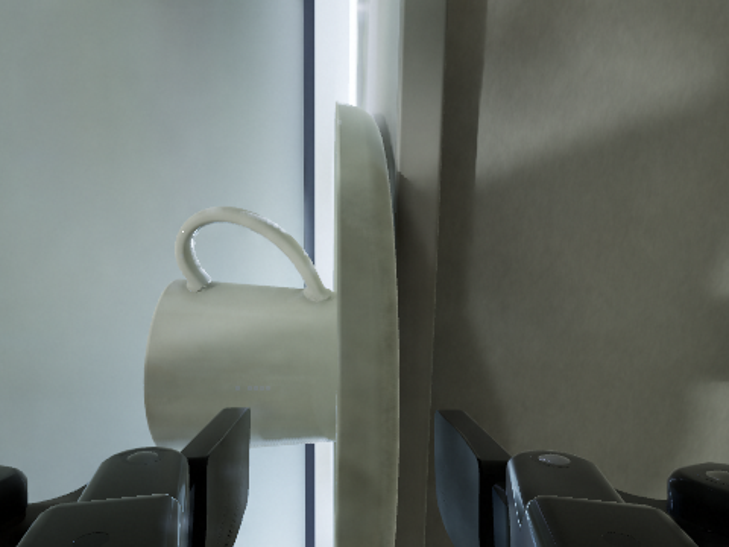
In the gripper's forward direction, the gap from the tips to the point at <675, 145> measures 8 cm.
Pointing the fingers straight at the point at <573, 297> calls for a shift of 10 cm right and 4 cm up.
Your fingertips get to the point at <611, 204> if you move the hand 11 cm right, 7 cm up and 8 cm forward.
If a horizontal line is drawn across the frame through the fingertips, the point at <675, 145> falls above it.
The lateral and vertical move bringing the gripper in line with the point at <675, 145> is 13 cm right and 10 cm up.
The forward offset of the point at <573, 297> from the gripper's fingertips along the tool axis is 9 cm.
